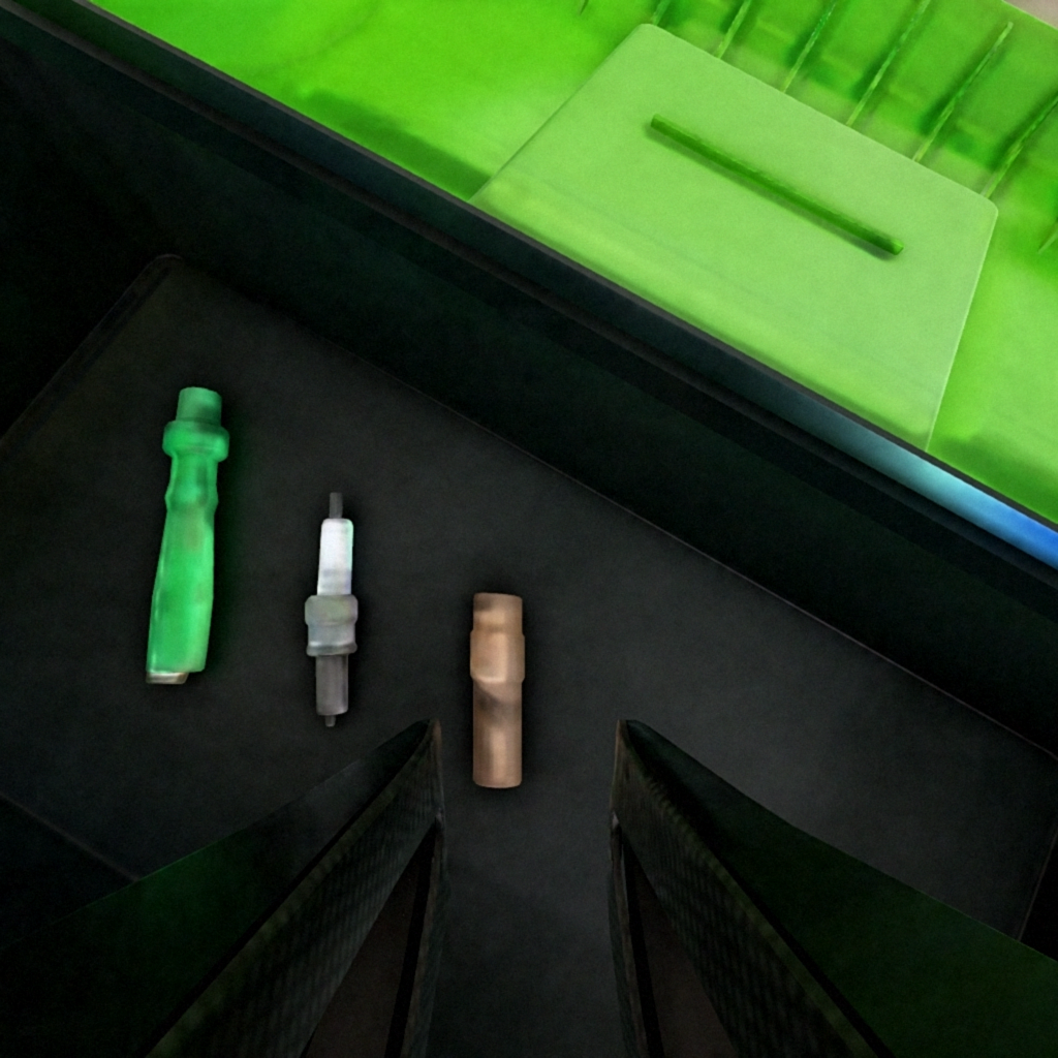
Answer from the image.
How long is the copper-brown tube? -> Approximately 55 millimetres.
Next, the distance between the copper-brown tube at (492, 613) and the spark plug at (332, 688). -> It's about 54 millimetres.
How broad is the copper-brown tube? -> I'd put it at 14 millimetres.
What's the distance from my viewpoint to the spark plug? -> Close to 166 millimetres.
